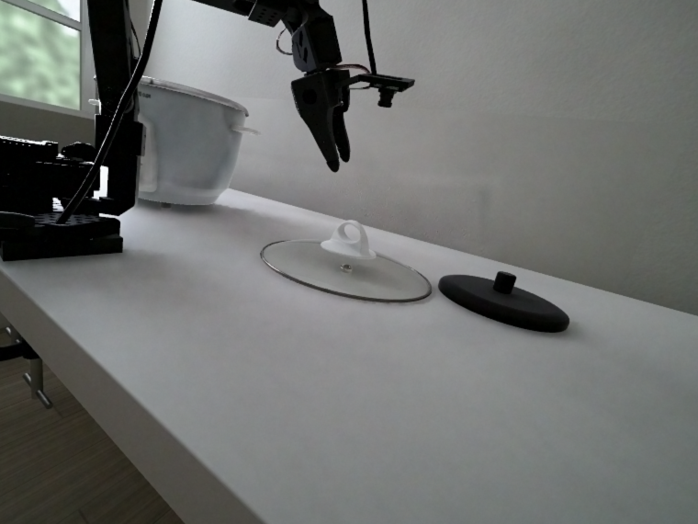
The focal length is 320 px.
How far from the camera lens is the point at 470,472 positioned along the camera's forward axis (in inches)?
5.46

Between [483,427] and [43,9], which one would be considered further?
[43,9]

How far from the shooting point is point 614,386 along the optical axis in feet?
0.804

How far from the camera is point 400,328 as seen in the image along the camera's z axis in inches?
9.91

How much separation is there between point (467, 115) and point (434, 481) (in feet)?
2.195

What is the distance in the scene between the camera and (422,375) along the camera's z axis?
19.7cm

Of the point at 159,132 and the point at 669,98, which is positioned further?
the point at 669,98

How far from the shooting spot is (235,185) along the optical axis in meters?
0.946

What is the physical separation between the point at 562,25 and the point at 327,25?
19.64 inches

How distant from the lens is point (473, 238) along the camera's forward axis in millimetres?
684

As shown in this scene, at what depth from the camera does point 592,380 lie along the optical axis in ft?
0.809

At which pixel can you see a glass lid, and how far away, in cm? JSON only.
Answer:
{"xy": [340, 260], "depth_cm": 33.1}

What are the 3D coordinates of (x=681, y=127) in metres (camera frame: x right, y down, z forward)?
(0.481, -0.202, 0.540)

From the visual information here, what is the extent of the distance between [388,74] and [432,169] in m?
0.233

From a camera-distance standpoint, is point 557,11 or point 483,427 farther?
point 557,11

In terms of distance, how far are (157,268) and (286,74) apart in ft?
2.475

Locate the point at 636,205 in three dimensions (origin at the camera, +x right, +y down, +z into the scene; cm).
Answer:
(44.6, -9.2, 57.6)

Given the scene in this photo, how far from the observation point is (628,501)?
148 millimetres
